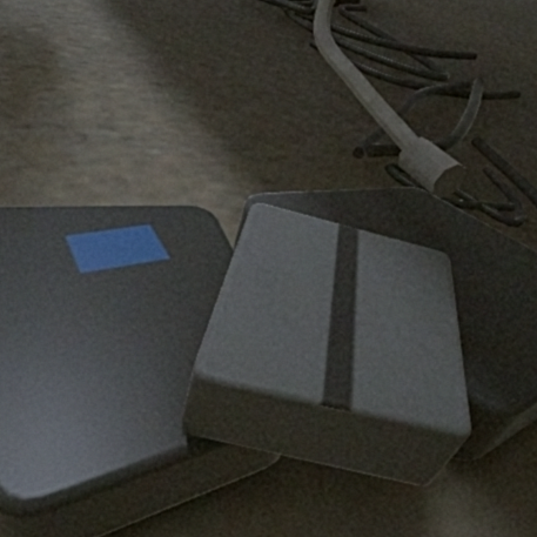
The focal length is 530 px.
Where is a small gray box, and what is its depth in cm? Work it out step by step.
Position in the image: (364, 384)
Edges: (211, 315), (465, 378)
Size in the image = sqrt((465 - 211)^2 + (378 - 315)^2) = 262 px
Actual size ≈ 6.8 cm
Depth = focal length * actual size / size in the image = 530 * 6.8 / 262 = 13.8 cm
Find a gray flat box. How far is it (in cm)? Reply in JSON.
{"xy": [93, 344], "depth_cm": 16.1}
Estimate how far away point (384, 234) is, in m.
0.235
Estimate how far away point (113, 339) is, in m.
0.164
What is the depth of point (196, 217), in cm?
22.3
